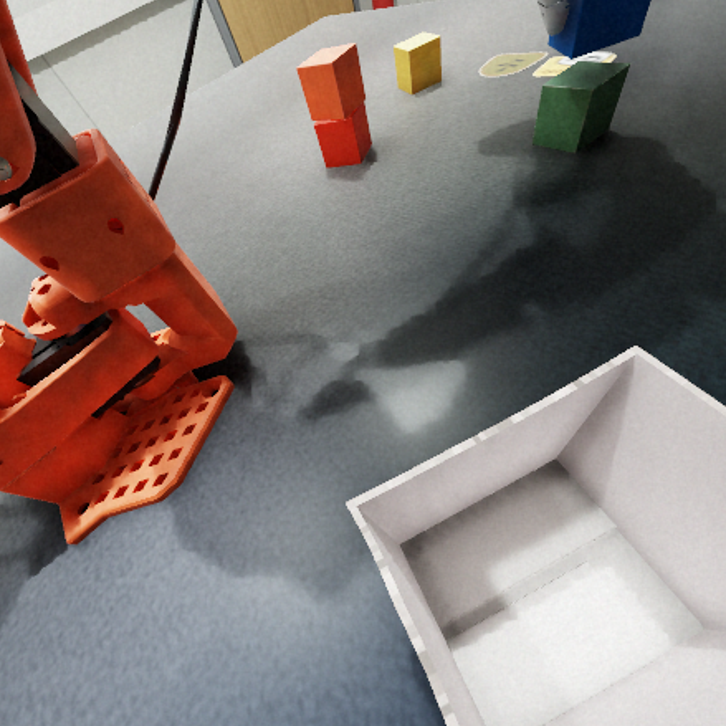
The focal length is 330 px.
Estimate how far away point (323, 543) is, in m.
0.107
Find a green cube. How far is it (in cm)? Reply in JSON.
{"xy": [574, 93], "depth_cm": 16.8}
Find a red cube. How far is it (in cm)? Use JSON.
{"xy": [351, 149], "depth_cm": 23.7}
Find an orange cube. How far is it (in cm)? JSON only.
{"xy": [341, 86], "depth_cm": 20.9}
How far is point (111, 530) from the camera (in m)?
0.130
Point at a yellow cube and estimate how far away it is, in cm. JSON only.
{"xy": [425, 62], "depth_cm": 27.6}
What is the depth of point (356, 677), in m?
0.087
